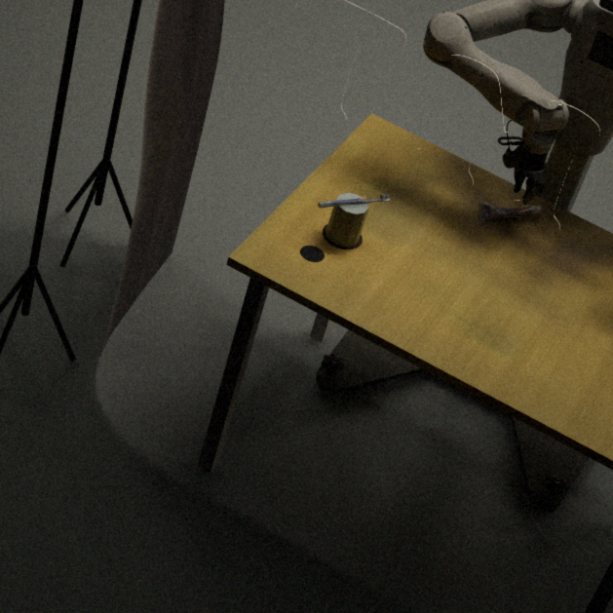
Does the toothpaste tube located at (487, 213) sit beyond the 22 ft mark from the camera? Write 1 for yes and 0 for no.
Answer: 0
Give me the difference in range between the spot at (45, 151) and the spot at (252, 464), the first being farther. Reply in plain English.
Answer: Roughly 2.6 ft farther from the camera.
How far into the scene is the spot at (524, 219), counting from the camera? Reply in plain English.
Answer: Roughly 14.7 ft from the viewpoint.
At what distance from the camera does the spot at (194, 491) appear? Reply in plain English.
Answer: The spot at (194, 491) sits about 14.8 ft away.
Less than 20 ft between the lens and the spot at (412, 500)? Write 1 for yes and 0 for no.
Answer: 1
